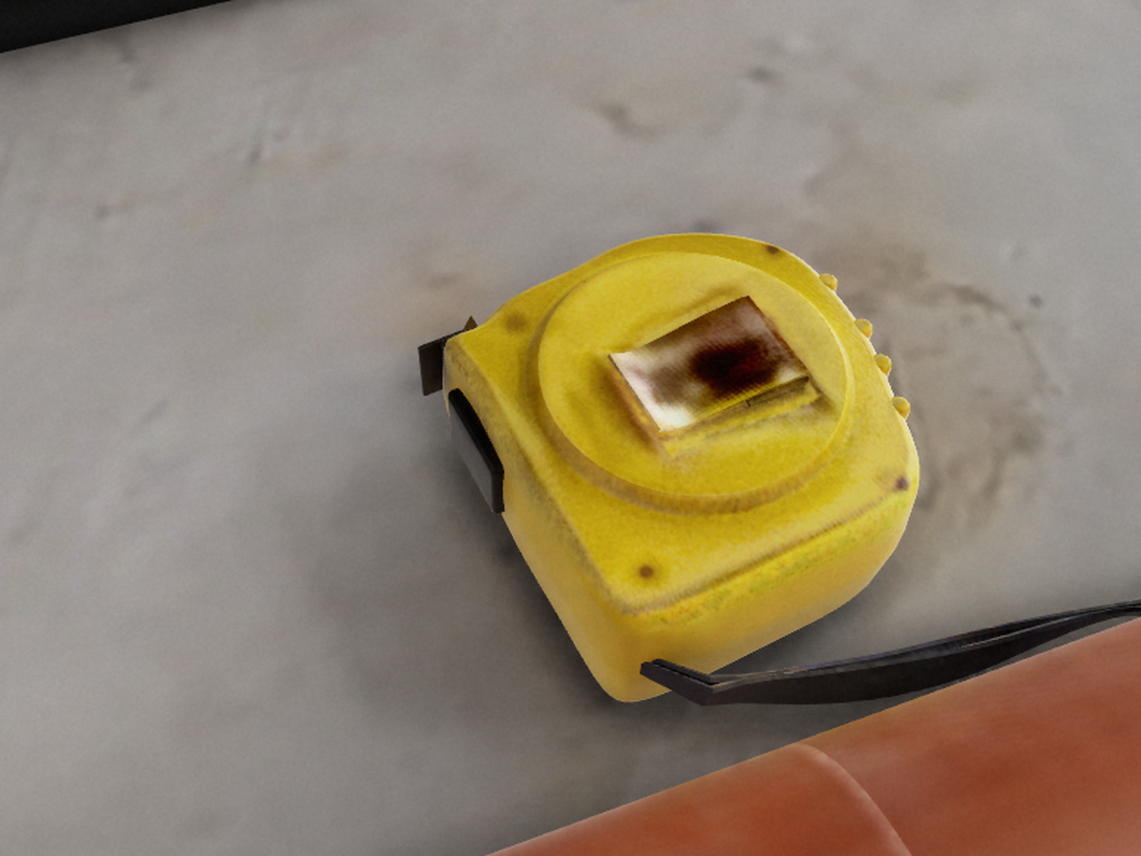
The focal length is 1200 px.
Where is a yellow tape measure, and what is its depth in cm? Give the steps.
Location: (749, 399)
Opposite edges: (735, 235), (892, 696)
Size in pixels = sqrt((892 - 735)**2 + (696 - 235)**2) = 487 px
Real size ~ 9.2 cm
Depth = focal length * real size / size in pixels = 1200 * 9.2 / 487 = 22.7 cm
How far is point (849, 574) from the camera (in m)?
0.209
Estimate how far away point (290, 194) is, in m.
0.299
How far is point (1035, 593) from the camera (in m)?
0.234
